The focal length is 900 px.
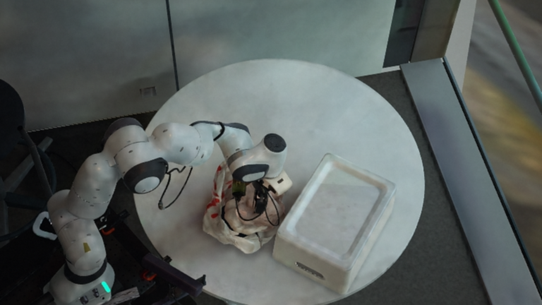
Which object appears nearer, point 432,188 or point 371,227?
point 371,227

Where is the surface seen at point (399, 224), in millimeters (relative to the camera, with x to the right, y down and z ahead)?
(431, 243, 3026)

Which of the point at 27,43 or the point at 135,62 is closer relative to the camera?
the point at 27,43

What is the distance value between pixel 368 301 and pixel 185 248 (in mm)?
1023

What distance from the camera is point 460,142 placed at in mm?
4080

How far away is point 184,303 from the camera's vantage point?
285.7 centimetres

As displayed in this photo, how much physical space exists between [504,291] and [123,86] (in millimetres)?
1839

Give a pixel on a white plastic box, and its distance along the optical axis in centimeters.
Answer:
(356, 218), 285.7 centimeters

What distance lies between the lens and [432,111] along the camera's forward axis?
13.684 ft

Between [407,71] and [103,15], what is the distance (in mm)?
1512

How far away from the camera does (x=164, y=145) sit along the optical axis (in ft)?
7.759

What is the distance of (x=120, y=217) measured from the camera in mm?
2966

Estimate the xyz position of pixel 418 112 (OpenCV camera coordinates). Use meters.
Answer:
(0.684, -0.184, 4.165)

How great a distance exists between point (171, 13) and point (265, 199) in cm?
119.6

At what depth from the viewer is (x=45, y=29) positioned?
355.4 cm

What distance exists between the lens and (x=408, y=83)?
4.255 meters

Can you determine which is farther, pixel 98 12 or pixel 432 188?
pixel 432 188

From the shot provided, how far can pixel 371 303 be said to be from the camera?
3.664 m
